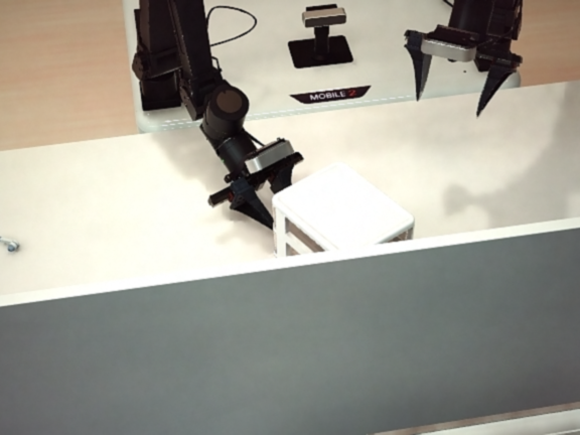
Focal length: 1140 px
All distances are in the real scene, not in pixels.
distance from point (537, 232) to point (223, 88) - 61 cm.
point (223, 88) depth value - 170 cm.
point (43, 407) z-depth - 131 cm.
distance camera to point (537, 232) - 126 cm.
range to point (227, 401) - 136 cm.
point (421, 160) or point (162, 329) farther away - Point (421, 160).
